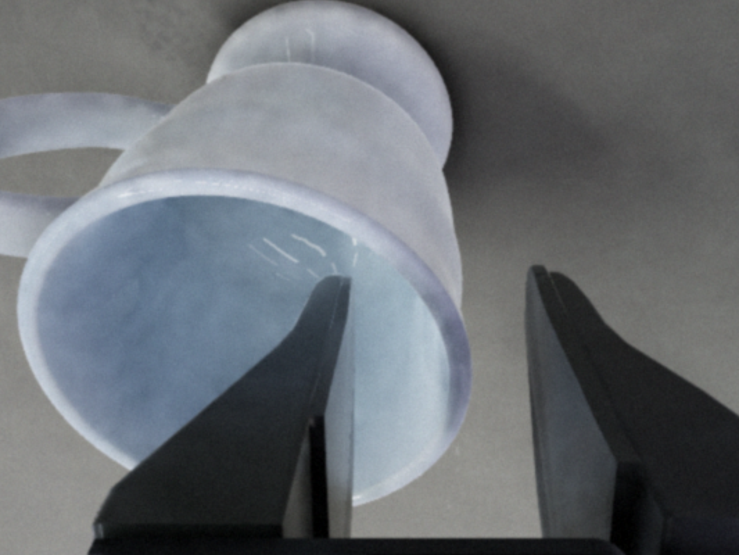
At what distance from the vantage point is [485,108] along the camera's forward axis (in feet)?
0.843

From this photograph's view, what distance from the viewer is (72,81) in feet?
0.884

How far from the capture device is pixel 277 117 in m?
0.185

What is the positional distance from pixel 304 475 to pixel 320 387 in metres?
0.015

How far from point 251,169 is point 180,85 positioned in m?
0.111

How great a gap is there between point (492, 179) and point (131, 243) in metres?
0.100

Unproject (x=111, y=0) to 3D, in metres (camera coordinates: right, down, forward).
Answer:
(-0.064, -0.069, 0.253)

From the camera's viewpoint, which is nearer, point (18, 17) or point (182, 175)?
point (182, 175)

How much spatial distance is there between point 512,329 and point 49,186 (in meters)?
0.142

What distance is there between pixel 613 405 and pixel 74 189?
0.200 m

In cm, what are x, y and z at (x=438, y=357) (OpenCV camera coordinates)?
(1.3, 1.5, 19.3)

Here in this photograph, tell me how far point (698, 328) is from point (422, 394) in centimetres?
12.3

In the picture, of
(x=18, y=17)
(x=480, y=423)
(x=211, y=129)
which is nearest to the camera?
(x=211, y=129)

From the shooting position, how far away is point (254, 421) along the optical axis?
133 millimetres

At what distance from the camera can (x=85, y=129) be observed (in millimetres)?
221

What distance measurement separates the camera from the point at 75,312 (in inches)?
7.92

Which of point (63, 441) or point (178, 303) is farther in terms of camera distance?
point (63, 441)

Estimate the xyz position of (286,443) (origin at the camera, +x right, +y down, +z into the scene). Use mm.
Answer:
(-11, 21, 128)

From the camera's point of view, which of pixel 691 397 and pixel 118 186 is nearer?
pixel 691 397

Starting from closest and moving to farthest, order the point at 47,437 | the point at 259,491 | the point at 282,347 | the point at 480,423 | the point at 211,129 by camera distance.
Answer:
the point at 259,491, the point at 282,347, the point at 211,129, the point at 480,423, the point at 47,437

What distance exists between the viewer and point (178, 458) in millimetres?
125

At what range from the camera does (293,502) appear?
0.397 ft

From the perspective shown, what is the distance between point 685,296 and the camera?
0.285 meters
